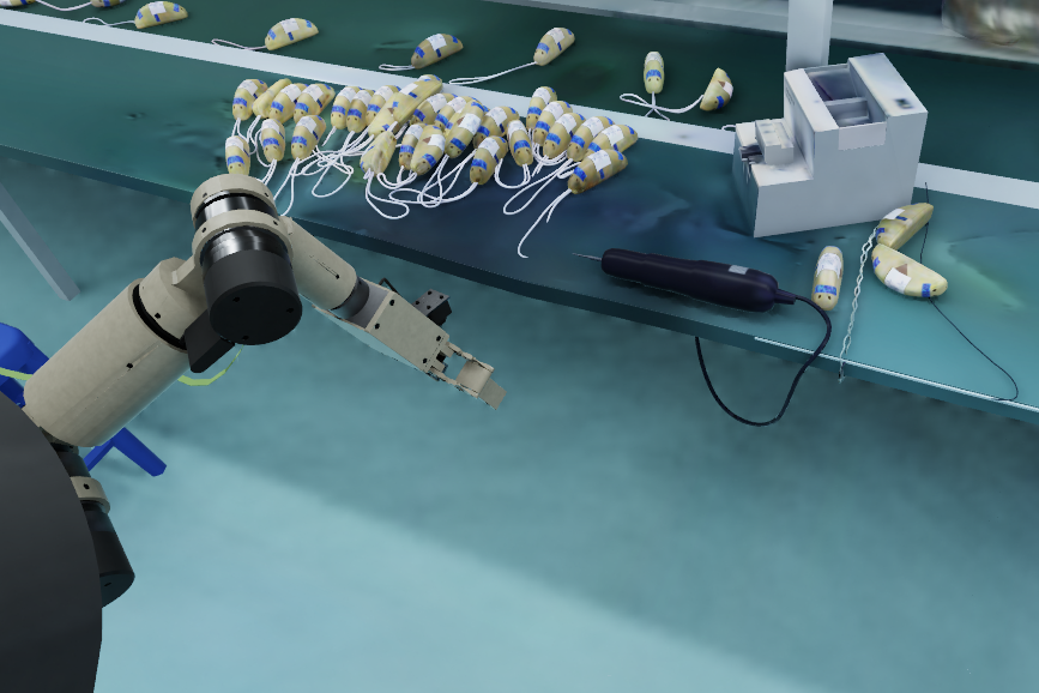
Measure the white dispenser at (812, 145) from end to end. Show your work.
True size ≈ 21.9 cm
Endpoints: (733, 157), (924, 130)
Apparent size = √((924 - 733)² + (157 - 130)²) = 193 px
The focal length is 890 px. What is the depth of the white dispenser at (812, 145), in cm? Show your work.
Depth = focal length · true size / apparent size = 890 · 21.9 / 193 = 101.0 cm
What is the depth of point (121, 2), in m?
1.709
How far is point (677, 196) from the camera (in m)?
1.140
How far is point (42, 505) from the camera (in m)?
0.067
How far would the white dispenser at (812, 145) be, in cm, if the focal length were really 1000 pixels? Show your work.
Depth = focal length · true size / apparent size = 1000 · 21.9 / 193 = 113.5 cm
